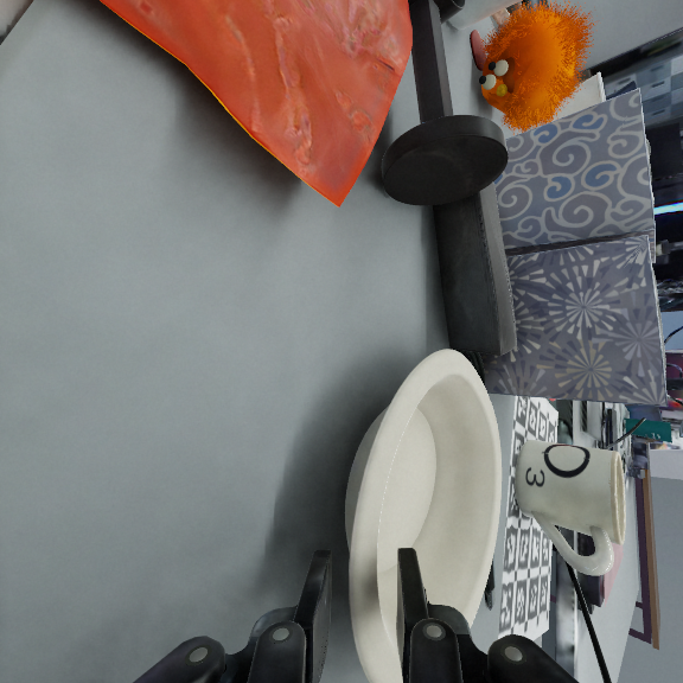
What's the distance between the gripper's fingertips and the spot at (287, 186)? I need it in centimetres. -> Approximately 16.4 cm.
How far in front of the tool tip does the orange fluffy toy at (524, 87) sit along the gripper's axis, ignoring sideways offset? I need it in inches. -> Close to 5.8 in.
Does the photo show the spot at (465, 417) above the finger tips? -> Yep.
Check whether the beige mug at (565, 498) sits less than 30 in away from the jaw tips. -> Yep
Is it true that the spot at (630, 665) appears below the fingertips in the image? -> Yep.
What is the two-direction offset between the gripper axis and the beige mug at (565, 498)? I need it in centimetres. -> Move the gripper 19.1 cm to the right and 6.4 cm down.
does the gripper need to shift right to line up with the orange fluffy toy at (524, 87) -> Yep
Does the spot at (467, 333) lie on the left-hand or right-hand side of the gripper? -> For the spot at (467, 333), it's right.
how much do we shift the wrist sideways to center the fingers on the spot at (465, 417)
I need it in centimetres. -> That's 6.3 cm to the right.
